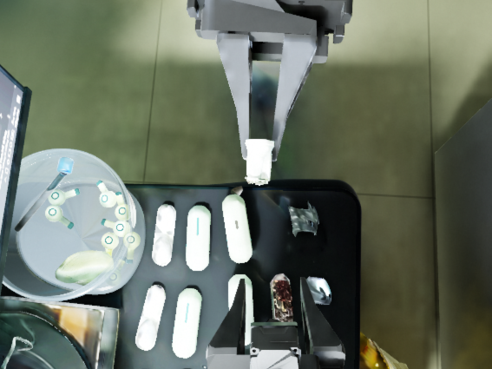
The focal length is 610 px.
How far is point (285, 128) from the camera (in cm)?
86.6
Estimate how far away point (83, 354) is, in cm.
47.2
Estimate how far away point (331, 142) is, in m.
0.857
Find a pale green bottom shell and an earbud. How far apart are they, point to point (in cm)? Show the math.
Pale green bottom shell: pixel (237, 253), depth ≈ 52.6 cm
Earbud: pixel (60, 195), depth ≈ 55.9 cm
Gap across the image ≈ 16.9 cm
Depth gap = 55.9 − 52.6 = 3.3 cm
Total distance = √(gap across the image² + depth gap²) = √(16.9² + 3.3²) = 17.2 cm
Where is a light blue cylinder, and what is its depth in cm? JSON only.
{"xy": [62, 168], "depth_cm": 50.1}
